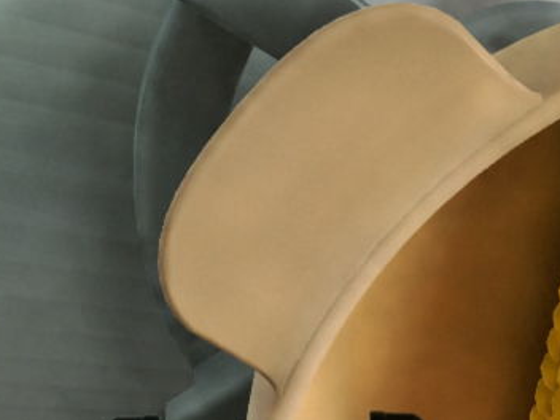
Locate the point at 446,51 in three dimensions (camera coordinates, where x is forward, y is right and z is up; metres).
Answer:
(0.104, 0.015, 0.015)

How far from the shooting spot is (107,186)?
0.622ft

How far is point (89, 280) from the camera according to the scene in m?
0.196

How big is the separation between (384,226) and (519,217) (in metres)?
0.056

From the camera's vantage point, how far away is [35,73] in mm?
181

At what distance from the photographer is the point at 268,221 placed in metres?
0.109

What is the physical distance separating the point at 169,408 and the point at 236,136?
89 millimetres

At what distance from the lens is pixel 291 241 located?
0.110 m

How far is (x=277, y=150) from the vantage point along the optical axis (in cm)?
10.6

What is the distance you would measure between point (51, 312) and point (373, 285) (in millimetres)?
63

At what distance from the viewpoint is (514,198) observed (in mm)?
159

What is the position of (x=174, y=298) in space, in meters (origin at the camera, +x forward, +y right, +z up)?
(0.111, -0.010, -0.008)

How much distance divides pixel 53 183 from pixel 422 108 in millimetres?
97

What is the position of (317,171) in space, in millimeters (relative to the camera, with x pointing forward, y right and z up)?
(107, 4, 4)

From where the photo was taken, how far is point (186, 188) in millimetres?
107

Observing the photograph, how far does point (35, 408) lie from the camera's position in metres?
0.203
